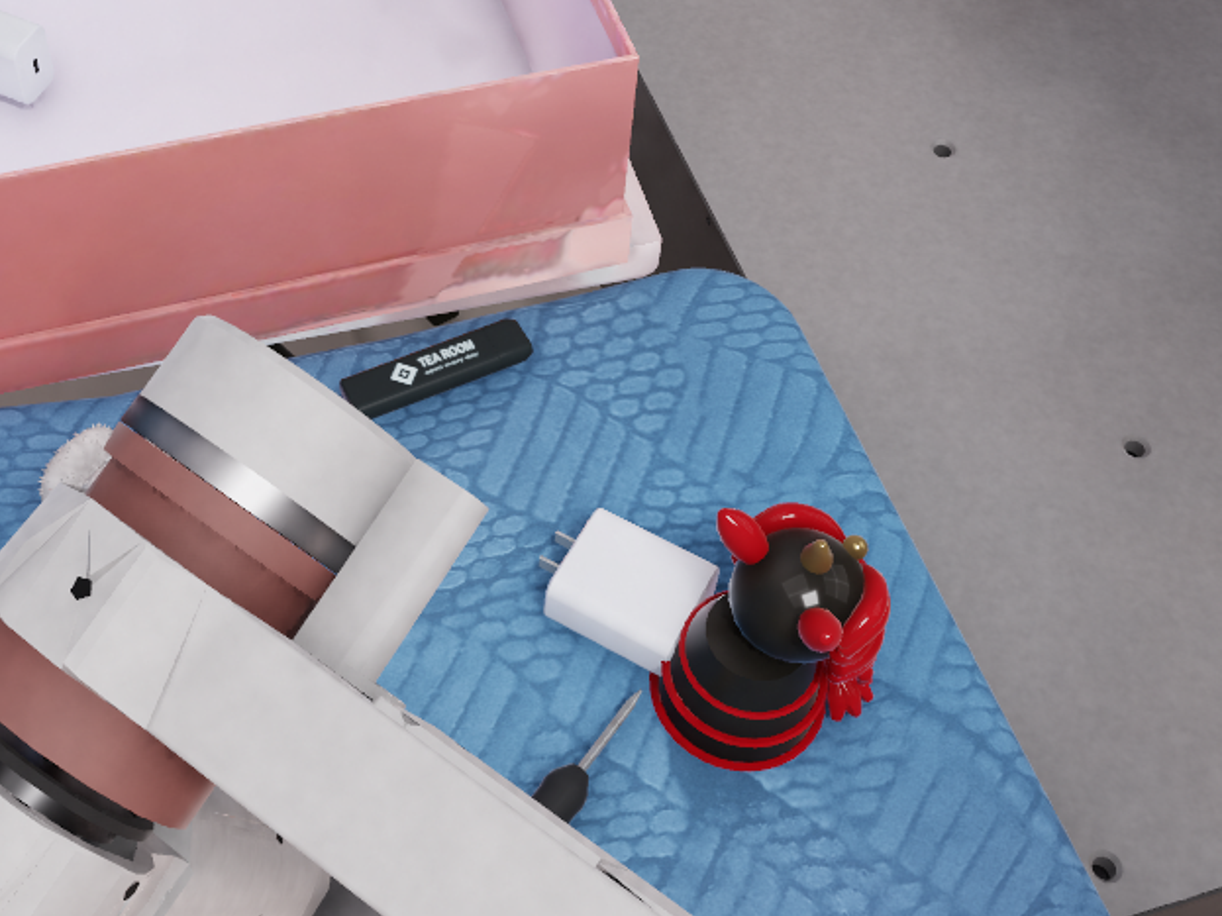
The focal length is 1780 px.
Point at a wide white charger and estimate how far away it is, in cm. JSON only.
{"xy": [636, 589], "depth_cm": 64.8}
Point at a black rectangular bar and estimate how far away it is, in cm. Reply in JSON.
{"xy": [365, 393], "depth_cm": 71.9}
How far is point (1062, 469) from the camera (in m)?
0.775
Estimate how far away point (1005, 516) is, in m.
0.760
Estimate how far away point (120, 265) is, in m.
0.696
